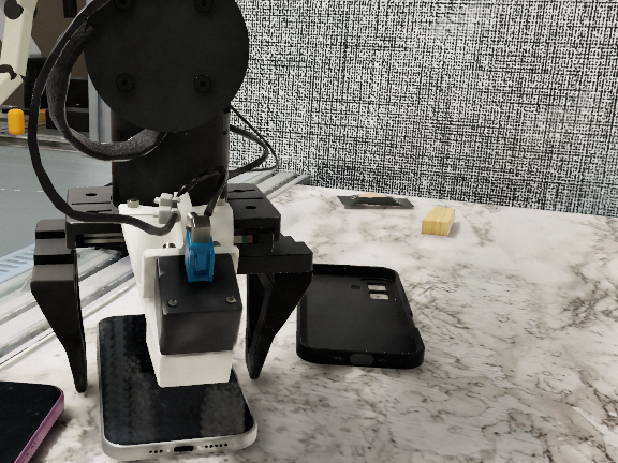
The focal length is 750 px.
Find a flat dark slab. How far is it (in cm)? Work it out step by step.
Location: (399, 203)
Edge pixels: (338, 198), (409, 200)
Apparent span = sqrt((409 - 338)^2 + (200 - 198)^2) = 71 px
True span ≈ 8.1 cm
Distance from the camera = focal length * true span / apparent span = 750 * 8.1 / 71 = 85.6 cm
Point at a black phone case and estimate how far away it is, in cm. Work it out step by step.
Location: (326, 323)
Edge pixels: (296, 313), (412, 318)
Apparent span = sqrt((412 - 296)^2 + (318 - 313)^2) = 116 px
True span ≈ 7.7 cm
Distance from the camera = focal length * true span / apparent span = 750 * 7.7 / 116 = 49.8 cm
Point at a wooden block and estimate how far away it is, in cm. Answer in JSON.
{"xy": [441, 223], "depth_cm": 70.0}
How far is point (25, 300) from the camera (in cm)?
51.3
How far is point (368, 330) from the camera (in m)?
0.473
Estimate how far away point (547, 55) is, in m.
0.853
